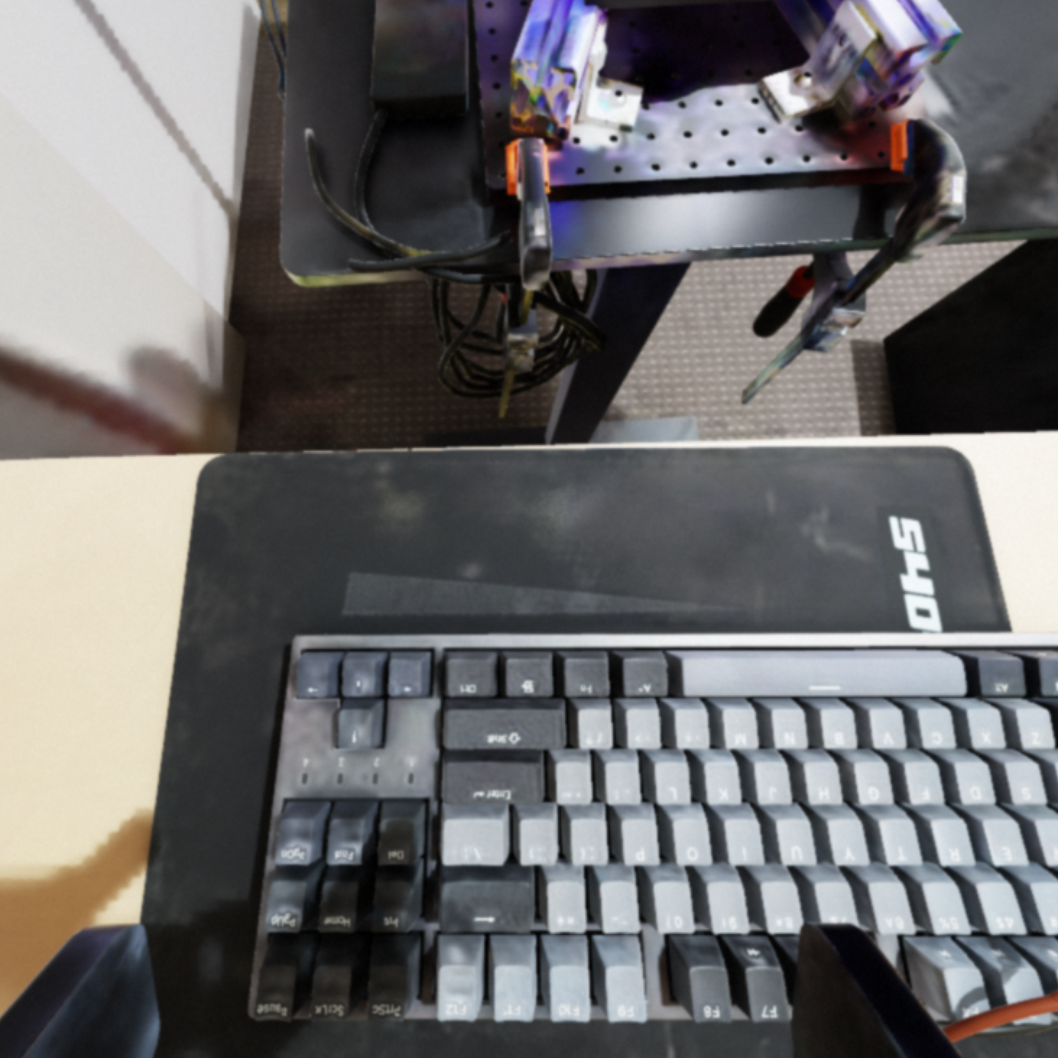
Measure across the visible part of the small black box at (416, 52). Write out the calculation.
True size ≈ 6.7 cm
Endpoints: (373, 52), (468, 52)
Size in pixels = 468 - 373 = 95 px
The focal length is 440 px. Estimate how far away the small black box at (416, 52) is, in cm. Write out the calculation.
Depth = focal length · true size / size in pixels = 440 · 6.7 / 95 = 31.0 cm
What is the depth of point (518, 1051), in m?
0.18
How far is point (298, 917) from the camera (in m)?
0.16
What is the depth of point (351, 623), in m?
0.21
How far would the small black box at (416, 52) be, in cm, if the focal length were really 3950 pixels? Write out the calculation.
Depth = focal length · true size / size in pixels = 3950 · 6.7 / 95 = 278.6 cm
